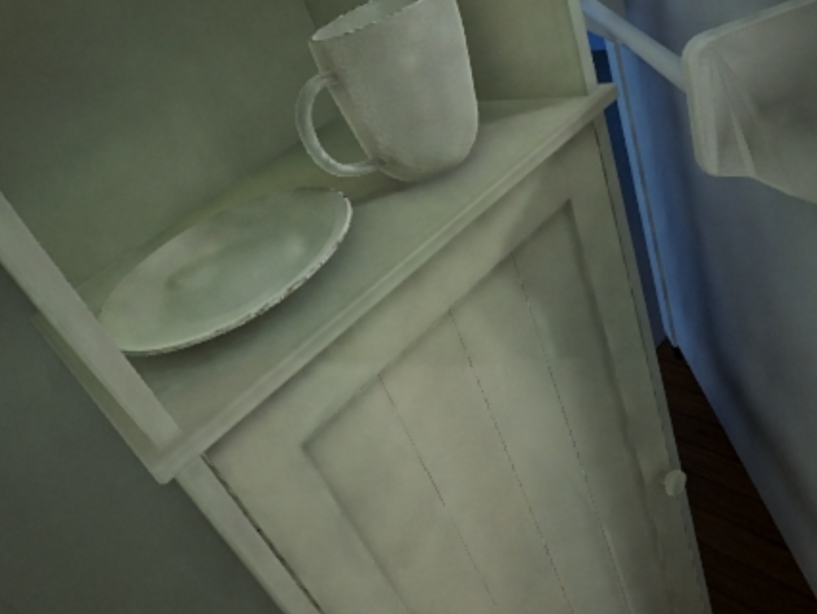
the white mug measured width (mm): 113
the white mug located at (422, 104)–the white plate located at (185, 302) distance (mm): 198
